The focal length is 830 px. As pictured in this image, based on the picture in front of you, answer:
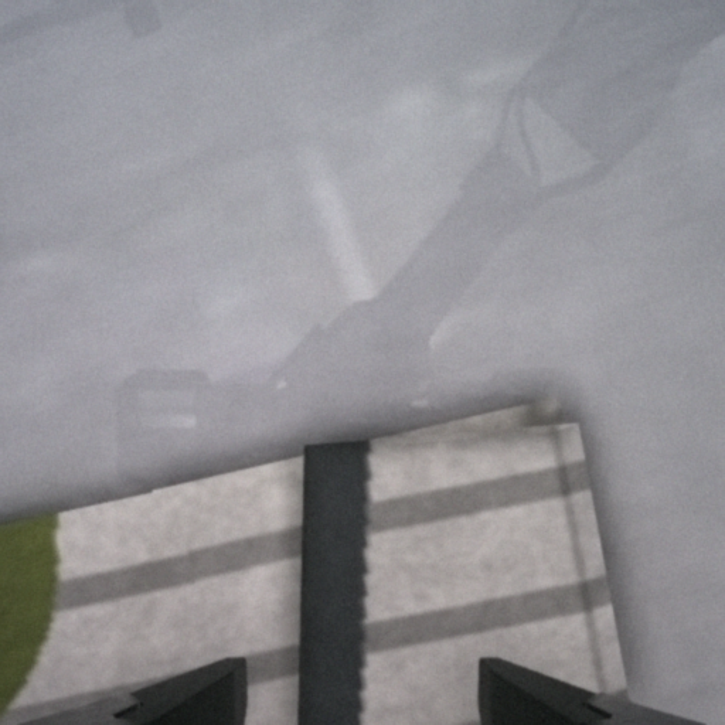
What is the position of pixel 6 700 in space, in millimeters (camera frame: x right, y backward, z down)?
(-80, -188, 76)

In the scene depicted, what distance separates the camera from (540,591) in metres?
0.182

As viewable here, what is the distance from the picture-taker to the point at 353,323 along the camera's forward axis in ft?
0.622

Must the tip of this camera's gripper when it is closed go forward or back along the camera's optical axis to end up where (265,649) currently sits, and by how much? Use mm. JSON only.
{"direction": "forward", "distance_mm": 33}

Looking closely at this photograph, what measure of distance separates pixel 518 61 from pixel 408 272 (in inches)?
2.04

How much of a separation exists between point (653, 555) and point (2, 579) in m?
0.151

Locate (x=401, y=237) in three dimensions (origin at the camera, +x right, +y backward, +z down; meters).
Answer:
(0.009, -0.187, -0.028)

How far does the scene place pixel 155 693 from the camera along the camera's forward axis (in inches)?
4.69

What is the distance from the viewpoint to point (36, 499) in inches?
7.65

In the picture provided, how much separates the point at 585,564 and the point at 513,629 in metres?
0.021

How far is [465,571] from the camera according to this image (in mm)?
182

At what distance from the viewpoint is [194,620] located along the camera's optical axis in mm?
187

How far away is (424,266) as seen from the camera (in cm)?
18.8

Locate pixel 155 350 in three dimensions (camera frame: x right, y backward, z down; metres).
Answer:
(-0.047, -0.190, -0.003)

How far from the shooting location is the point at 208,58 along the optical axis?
181mm

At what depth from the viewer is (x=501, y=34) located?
0.181 metres

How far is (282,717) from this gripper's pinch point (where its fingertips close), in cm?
4.5

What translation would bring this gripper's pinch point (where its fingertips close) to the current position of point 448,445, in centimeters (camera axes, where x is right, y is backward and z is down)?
(1.9, -2.7, -3.9)

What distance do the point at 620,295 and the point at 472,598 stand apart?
2.99 inches

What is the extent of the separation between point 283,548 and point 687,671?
0.341 feet

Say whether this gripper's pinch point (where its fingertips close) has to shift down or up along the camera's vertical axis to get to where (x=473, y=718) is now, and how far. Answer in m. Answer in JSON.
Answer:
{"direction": "down", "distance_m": 0.021}

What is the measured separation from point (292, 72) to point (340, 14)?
16 mm
